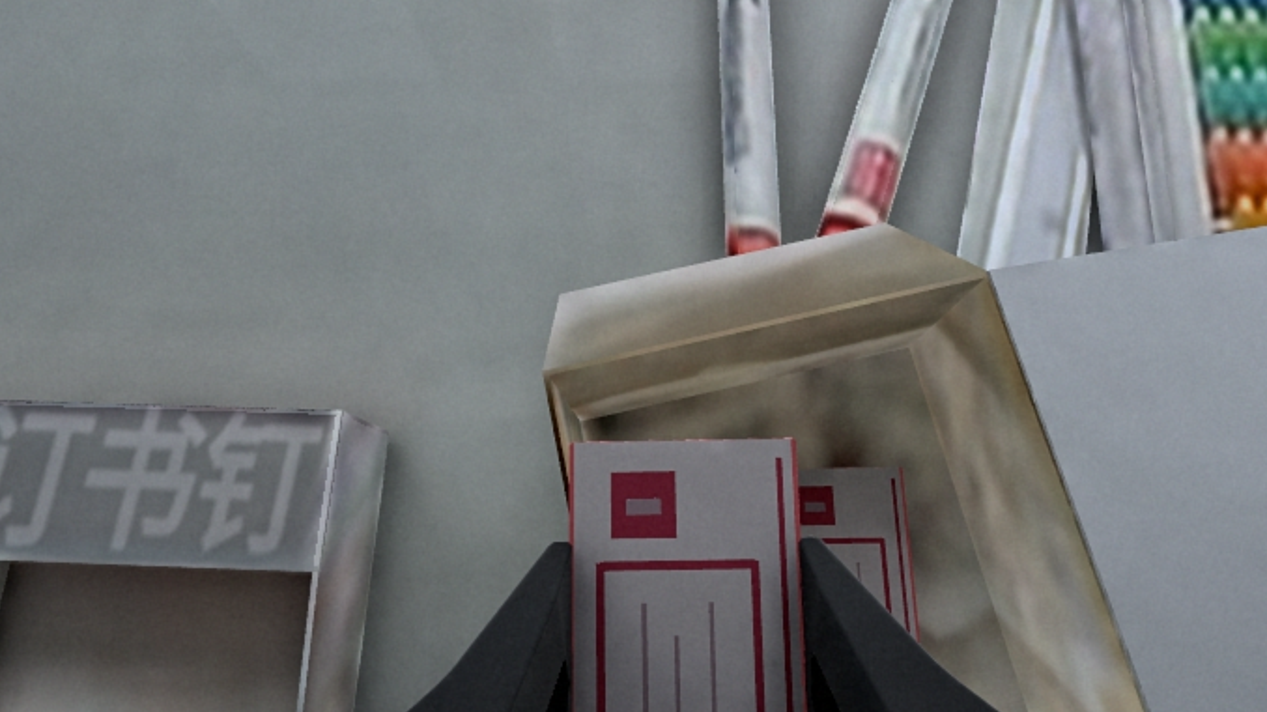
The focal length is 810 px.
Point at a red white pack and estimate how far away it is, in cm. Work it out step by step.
Position in the image: (675, 703)
Edge pixels: (572, 646), (803, 646)
Apparent size = 803 − 572 = 231 px
Physical size ≈ 2.9 cm
Depth = focal length × physical size ÷ apparent size = 810 × 2.9 ÷ 231 = 10.2 cm
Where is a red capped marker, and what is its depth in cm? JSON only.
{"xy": [912, 21], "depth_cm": 21.4}
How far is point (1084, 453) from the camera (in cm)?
14.3
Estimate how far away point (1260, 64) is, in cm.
20.3
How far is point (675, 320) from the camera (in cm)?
15.2
